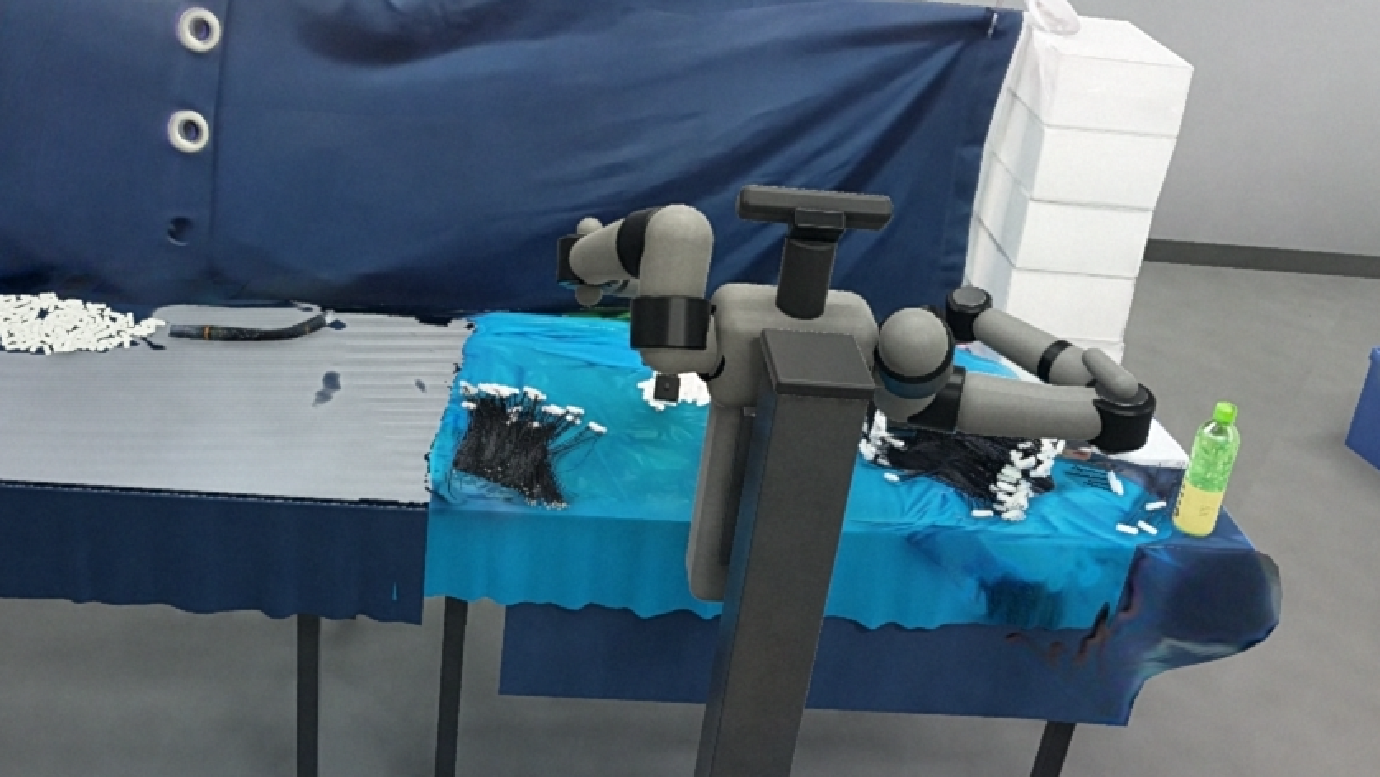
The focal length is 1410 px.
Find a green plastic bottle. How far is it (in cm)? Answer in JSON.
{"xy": [1209, 436], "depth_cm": 216.8}
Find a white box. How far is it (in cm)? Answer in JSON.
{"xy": [1105, 91], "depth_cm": 236.1}
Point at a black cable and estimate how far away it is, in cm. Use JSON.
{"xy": [238, 335], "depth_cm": 245.8}
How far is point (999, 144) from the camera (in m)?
2.63
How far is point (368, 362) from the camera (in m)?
2.44
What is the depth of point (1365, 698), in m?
3.09
